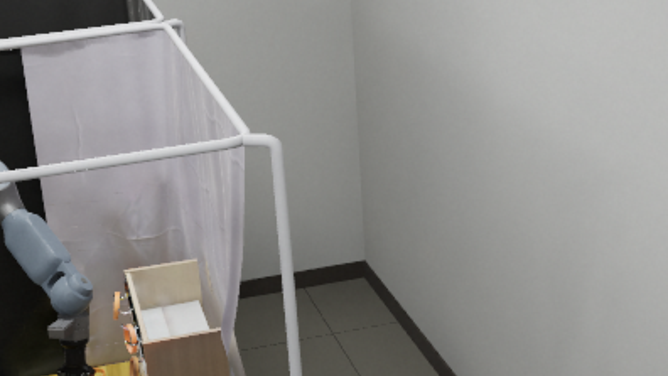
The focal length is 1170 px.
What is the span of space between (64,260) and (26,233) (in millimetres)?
115

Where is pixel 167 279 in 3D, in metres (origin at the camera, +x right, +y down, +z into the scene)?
(-0.402, 0.219, 2.806)

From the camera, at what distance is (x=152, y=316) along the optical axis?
2781mm

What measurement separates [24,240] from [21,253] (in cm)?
3.4

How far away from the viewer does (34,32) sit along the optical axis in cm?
389.2

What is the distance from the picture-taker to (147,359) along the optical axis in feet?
7.97

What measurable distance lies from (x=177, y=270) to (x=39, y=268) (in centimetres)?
32.8

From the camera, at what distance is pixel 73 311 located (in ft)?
8.92

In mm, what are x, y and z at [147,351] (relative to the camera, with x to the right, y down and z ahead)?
(-390, 342, 2422)

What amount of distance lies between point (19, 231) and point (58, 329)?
0.877 ft

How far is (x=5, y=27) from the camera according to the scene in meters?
3.86

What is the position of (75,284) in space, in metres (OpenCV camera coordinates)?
(-0.607, 0.224, 2.711)

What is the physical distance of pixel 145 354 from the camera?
2.42 metres

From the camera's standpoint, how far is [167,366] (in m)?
2.45

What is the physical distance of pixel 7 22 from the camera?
3857 millimetres

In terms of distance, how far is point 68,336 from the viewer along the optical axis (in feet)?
8.93
